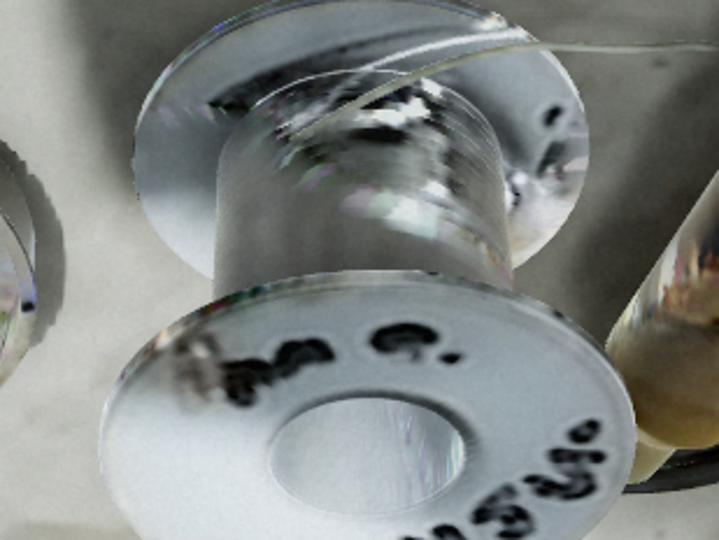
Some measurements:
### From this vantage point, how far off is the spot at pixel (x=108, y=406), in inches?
7.9

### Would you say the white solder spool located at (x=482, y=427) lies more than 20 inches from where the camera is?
No.

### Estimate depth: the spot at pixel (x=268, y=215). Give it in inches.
8.4

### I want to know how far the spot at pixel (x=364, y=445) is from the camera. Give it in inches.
8.7

